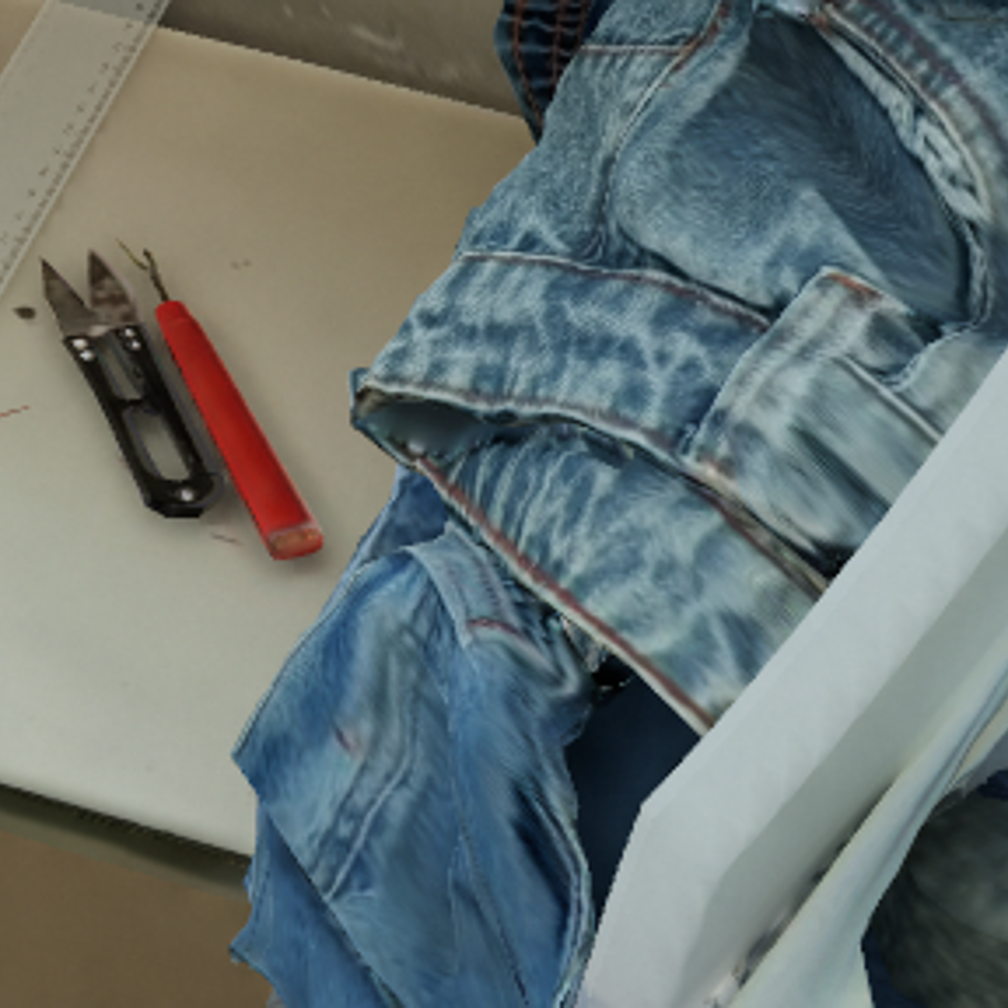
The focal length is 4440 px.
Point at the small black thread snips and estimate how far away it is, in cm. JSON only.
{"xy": [103, 295], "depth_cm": 121.8}
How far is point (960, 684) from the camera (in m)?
0.837
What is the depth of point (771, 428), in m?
0.931
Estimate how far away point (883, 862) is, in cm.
85.3
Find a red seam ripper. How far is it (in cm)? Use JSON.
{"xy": [264, 484], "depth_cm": 116.1}
